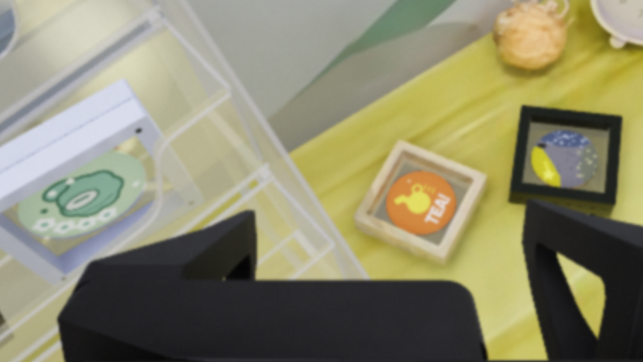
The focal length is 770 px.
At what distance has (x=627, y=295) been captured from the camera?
14.0 centimetres

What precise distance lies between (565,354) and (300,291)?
8.2cm

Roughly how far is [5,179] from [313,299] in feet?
0.525

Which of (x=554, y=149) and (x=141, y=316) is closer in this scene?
(x=141, y=316)

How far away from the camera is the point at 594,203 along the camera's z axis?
486 mm

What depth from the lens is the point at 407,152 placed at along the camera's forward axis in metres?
0.523

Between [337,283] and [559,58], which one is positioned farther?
[559,58]

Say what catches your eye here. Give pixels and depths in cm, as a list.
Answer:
- small wooden picture box (431, 209): 50.8 cm
- small orange figurine (532, 34): 52.8 cm
- black box (552, 157): 51.1 cm

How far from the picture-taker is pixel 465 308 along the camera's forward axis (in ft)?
0.413

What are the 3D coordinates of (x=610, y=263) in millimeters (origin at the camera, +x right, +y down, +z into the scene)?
(57, 16, 148)

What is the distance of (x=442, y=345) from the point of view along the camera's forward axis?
0.117 metres

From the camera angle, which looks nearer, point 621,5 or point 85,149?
point 85,149

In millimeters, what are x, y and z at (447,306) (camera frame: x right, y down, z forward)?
(21, 21, 125)

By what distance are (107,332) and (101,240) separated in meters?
0.188

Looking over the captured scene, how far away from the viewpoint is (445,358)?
11.4cm

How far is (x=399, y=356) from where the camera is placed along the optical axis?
116 mm

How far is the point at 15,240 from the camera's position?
269mm

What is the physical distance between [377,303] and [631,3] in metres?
0.473
